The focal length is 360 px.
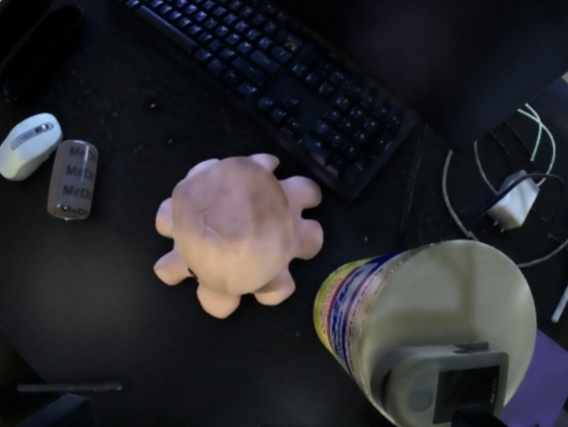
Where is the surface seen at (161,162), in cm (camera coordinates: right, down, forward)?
(-13.8, -5.7, 38.9)

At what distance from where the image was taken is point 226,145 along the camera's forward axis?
1.303ft

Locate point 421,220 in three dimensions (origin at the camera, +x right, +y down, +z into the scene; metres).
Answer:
(0.156, 0.009, 0.394)

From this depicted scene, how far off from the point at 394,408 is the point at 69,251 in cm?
37.4

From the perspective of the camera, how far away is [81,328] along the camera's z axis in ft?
1.145

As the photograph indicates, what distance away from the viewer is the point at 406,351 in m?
0.151

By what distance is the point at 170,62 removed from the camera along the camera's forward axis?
414mm

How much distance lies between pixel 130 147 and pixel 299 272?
238 mm

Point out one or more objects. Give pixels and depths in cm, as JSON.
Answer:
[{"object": "small grey gadget", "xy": [433, 382], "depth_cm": 12.6}]

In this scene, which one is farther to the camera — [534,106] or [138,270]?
[534,106]

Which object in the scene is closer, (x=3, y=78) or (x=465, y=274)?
(x=465, y=274)

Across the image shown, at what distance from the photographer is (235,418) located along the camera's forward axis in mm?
342

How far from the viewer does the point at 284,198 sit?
316 millimetres

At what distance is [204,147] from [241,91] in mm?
74

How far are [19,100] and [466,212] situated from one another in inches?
23.18

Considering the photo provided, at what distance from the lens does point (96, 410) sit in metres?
0.332

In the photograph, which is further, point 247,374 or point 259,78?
point 259,78

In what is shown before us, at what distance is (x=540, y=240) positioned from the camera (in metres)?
0.398
